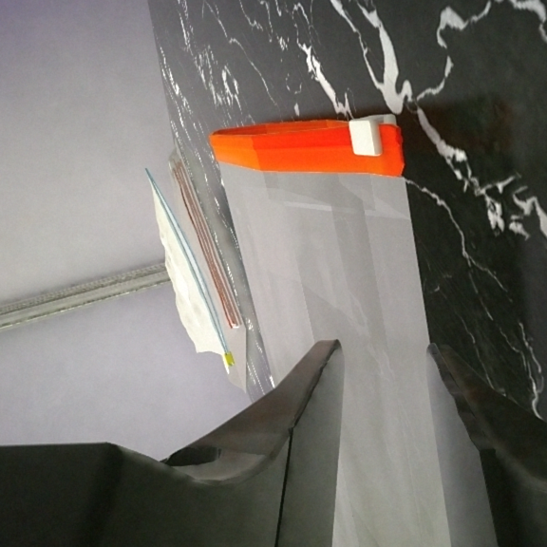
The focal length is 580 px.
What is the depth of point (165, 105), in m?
0.777
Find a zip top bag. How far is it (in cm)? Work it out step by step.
Location: (191, 299)
Edge pixels: (144, 168), (211, 351)
Apparent size = √((211 - 144)² + (351 - 168)²) = 195 px
True size ≈ 25.4 cm
Distance = focal length × true size / apparent size = 580 × 25.4 / 195 = 75.5 cm
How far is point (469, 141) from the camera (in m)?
0.153
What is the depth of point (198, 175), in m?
0.659
